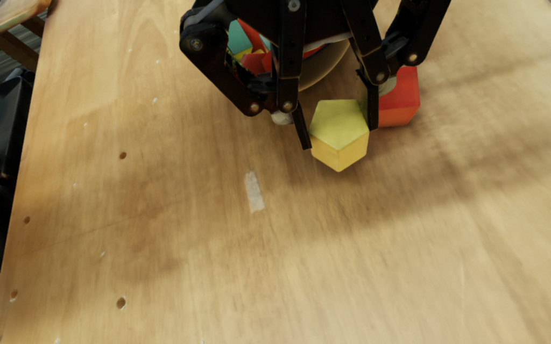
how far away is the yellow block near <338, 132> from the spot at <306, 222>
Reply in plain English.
It comes to 9.4 cm.

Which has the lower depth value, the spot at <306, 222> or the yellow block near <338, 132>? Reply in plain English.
Going with the yellow block near <338, 132>.

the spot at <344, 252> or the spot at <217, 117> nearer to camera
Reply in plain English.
I'd say the spot at <344, 252>.

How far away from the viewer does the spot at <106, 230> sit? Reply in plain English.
It's 33.9 cm away.

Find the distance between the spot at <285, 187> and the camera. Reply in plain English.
Close to 30.0 cm.

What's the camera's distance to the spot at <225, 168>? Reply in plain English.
32.7 cm or so.

